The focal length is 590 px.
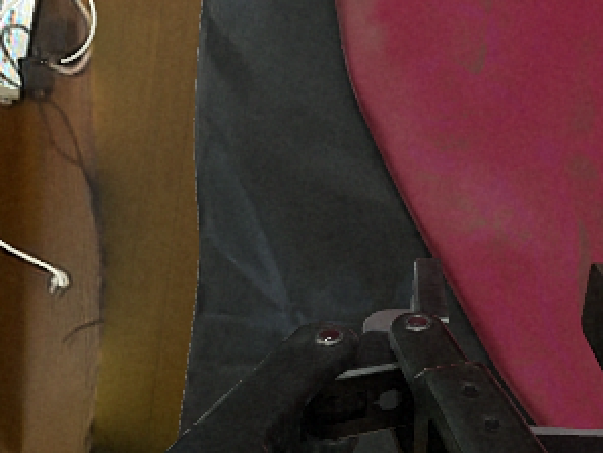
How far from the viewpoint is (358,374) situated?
0.116 m

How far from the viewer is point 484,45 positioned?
1.018ft

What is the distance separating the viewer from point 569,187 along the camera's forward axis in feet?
0.970

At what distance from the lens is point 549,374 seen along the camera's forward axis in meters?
0.308

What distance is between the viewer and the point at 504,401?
0.088 meters

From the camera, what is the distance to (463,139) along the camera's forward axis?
0.319m

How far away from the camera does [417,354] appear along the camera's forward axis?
10.9 centimetres

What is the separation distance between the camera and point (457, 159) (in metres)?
0.321

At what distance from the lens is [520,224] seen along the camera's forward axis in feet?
1.012
